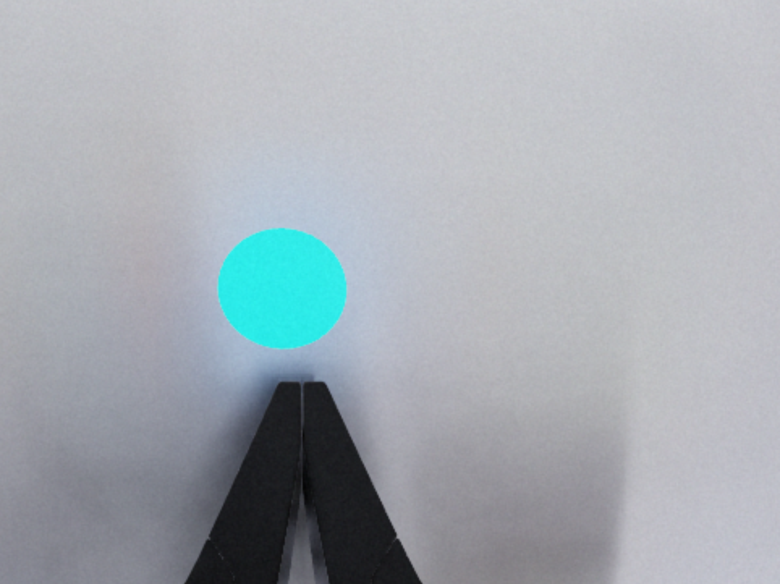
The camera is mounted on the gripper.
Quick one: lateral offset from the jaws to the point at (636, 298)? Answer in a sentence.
The off-center distance of the point at (636, 298) from the gripper centerline is 67 millimetres to the right.
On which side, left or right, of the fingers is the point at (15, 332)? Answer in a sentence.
To bring the tool in line with the point at (15, 332), nudge it left.
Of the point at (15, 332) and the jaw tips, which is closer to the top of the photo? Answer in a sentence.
The point at (15, 332) is closer to the top edge than the jaw tips.
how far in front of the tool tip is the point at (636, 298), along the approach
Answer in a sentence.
The approach depth from the fingertips to the point at (636, 298) is about 11 millimetres.
